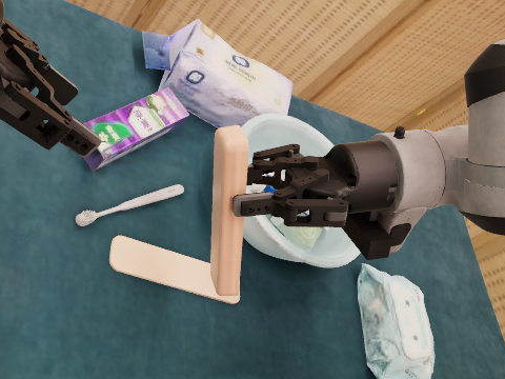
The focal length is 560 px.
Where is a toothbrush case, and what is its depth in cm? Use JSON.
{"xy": [225, 260], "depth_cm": 59.6}
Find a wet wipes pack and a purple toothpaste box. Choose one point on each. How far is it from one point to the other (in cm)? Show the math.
Wet wipes pack: at (394, 353), depth ≈ 83.7 cm
Purple toothpaste box: at (109, 128), depth ≈ 76.8 cm
Gap across the image ≈ 52.7 cm
Depth gap = 83.7 - 76.8 = 6.9 cm
Total distance = √(gap across the image² + depth gap²) = √(52.7² + 6.9²) = 53.1 cm
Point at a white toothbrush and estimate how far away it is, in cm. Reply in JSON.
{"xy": [88, 217], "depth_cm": 71.4}
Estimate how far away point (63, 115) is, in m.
0.429
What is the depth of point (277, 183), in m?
0.609
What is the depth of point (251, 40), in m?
1.508
